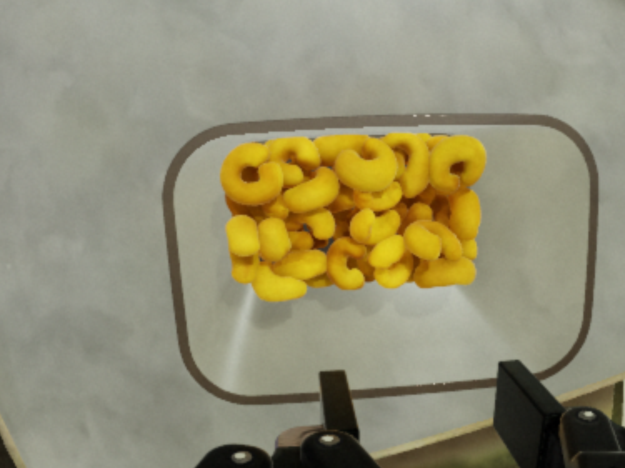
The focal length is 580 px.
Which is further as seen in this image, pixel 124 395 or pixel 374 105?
pixel 124 395

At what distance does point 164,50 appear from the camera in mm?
332

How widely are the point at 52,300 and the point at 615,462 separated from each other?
1.141 ft

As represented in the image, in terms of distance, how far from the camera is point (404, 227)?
0.330 meters

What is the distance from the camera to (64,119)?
0.336 meters

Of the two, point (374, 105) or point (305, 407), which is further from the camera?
point (305, 407)

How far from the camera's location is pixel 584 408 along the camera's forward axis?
0.395 ft

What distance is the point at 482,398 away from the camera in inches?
14.86

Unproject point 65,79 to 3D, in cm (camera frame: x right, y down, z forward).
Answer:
(-15.1, -9.8, 33.1)

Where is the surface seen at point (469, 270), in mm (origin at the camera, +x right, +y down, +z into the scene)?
(87, 19, 314)

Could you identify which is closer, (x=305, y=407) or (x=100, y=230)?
(x=100, y=230)

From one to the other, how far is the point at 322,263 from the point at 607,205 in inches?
7.79

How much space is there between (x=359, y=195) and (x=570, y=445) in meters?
0.210

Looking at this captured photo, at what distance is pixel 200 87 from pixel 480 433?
0.591m

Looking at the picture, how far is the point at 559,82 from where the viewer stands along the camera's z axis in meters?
0.342

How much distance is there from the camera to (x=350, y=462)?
0.106 meters

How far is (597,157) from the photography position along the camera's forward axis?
0.351 meters

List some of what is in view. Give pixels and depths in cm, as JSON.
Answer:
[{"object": "puff", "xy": [365, 232], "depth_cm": 30.8}]
